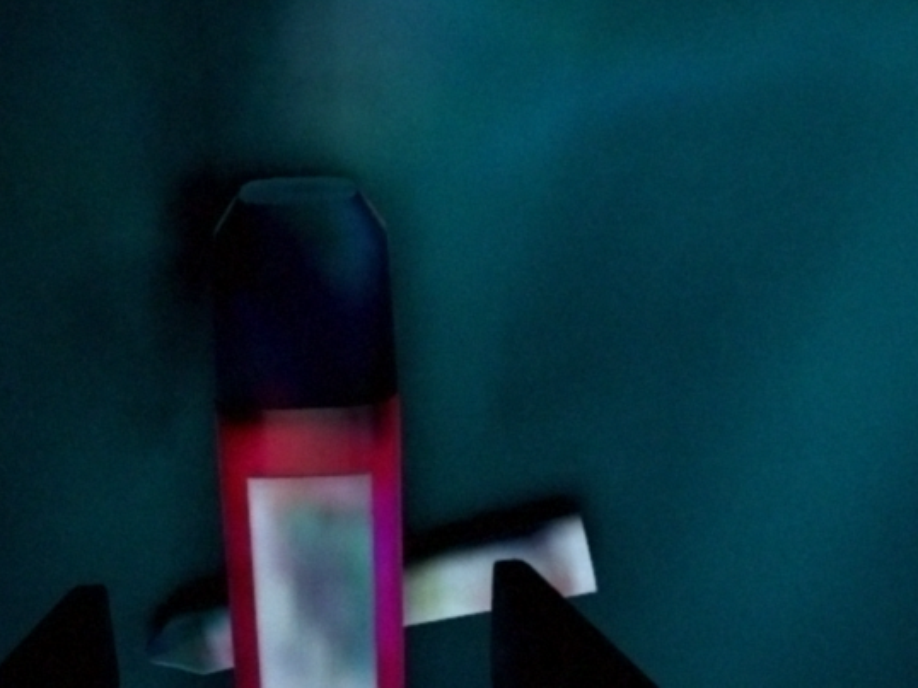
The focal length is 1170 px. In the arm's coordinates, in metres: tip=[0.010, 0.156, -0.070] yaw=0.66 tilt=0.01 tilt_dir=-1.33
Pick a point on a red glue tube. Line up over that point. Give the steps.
Red glue tube: pixel (326, 545)
Going straight down, the gripper lands at: (302, 561)
Error right in the image: about 0.003 m
Error up in the image: about 0.002 m
Image right, in the arm's axes = (cos(yaw), sin(yaw)) = (cos(0.66), sin(0.66)) = (0.790, 0.613)
Image up, in the arm's axes = (-sin(yaw), cos(yaw)) = (-0.613, 0.790)
Move = error right * image right + error up * image up = 0.003 * (0.790, 0.613) + 0.002 * (-0.613, 0.790) = (0.001, 0.003) m
Target = tip + move = (0.010, 0.156) + (0.001, 0.003) = (0.011, 0.159) m
Distance to move = sqrt(0.001^2 + 0.003^2) = 0.003 m
Lined up before moving (within 0.02 m)? 0.003 < 0.02, so yes
